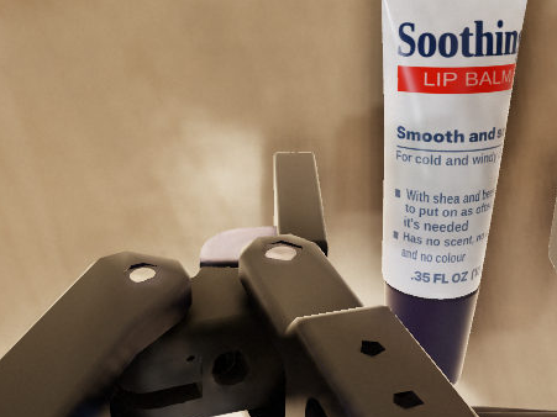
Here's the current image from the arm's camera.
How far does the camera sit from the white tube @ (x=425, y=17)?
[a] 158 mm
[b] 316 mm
a
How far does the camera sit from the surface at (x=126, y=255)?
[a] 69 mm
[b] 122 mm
b
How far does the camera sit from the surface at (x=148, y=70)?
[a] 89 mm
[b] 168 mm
b
